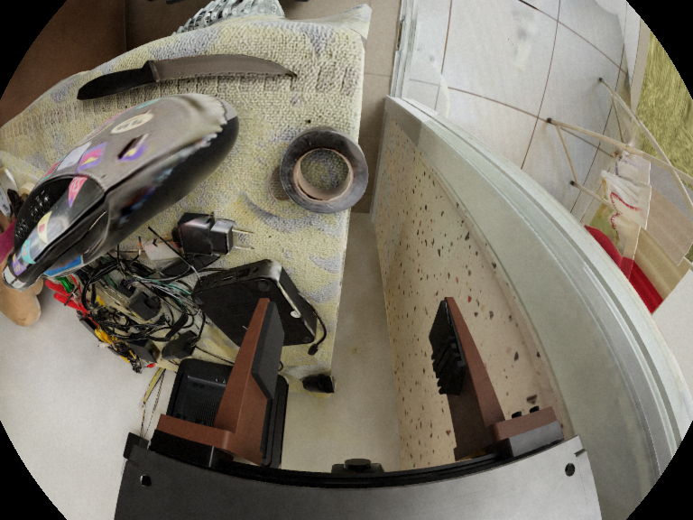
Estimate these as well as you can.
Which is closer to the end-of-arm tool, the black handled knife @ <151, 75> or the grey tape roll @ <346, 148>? the grey tape roll
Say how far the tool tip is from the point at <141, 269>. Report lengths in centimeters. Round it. 33 cm
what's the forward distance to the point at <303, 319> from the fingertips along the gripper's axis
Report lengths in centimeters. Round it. 12 cm
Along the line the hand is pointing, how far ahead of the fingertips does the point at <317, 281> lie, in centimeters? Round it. 14 cm
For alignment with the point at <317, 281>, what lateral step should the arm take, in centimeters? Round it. left by 4 cm
